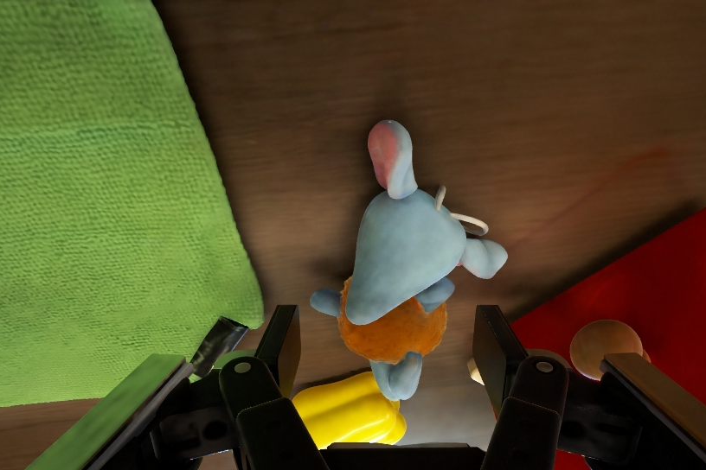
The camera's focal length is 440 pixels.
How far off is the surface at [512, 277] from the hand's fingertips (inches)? 2.8 inches
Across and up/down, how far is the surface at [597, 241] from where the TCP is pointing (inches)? Right 3.6 inches / up 0.8 inches
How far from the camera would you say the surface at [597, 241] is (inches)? 7.4 inches
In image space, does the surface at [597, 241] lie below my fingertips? No
